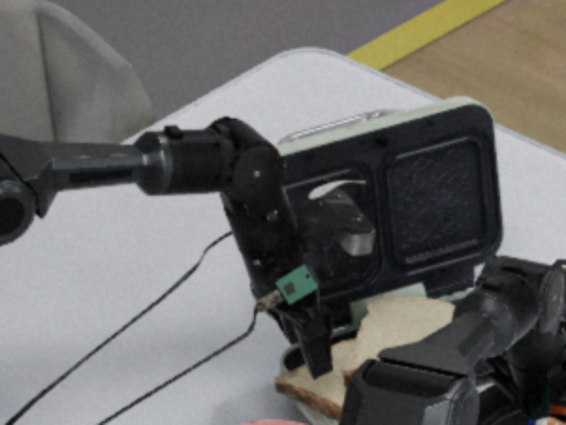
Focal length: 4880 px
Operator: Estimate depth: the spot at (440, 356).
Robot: Close to 399 centimeters.
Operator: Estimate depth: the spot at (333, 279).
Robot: Close to 453 centimeters.
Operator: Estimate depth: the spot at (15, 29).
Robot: Close to 491 centimeters.
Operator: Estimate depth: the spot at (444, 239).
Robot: Close to 457 centimeters.
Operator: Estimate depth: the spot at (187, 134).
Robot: Close to 426 centimeters.
